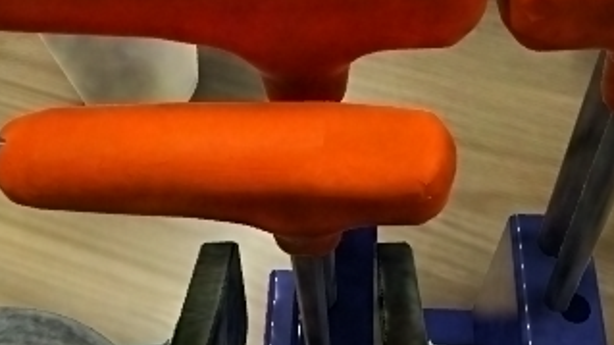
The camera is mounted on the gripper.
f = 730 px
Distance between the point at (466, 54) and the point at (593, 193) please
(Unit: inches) Roughly 8.9in
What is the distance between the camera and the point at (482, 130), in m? Roughly 0.352m
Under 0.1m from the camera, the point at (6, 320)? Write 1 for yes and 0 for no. 0
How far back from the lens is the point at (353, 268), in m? Roughly 0.223m
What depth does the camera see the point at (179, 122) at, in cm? Roughly 11.3cm
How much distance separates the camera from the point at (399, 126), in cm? Roughly 11.1cm
